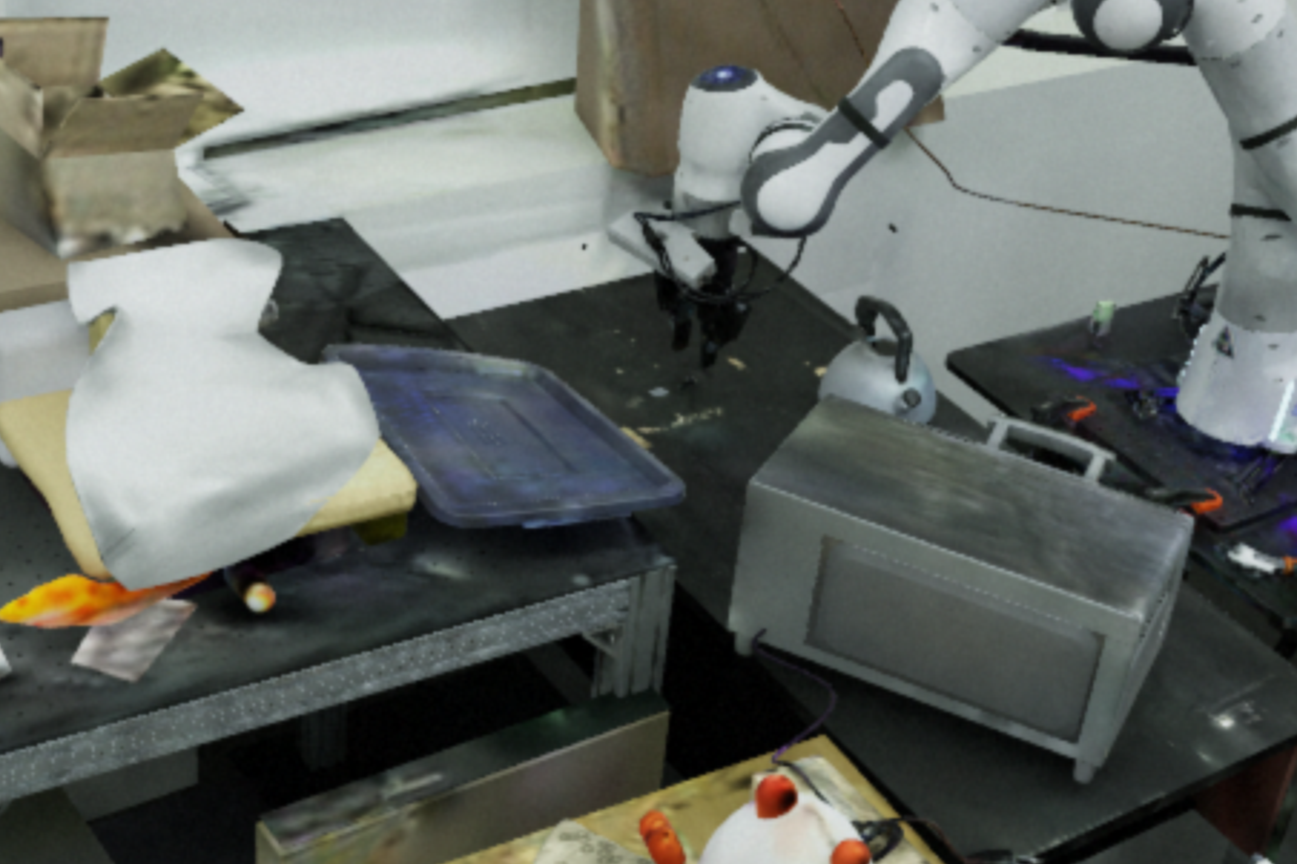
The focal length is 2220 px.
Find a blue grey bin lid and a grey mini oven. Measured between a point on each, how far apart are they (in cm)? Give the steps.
Blue grey bin lid: at (497, 429), depth ≈ 223.6 cm
Grey mini oven: at (965, 564), depth ≈ 201.8 cm
Gap in the image plane ≈ 47.9 cm
Depth gap = 223.6 - 201.8 = 21.8 cm
Straight-line distance = √(gap in the image plane² + depth gap²) = √(47.9² + 21.8²) = 52.6 cm
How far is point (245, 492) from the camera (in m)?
1.960
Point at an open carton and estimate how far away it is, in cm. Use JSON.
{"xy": [90, 147], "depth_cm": 213.5}
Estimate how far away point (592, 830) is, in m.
1.919
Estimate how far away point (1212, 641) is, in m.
2.326
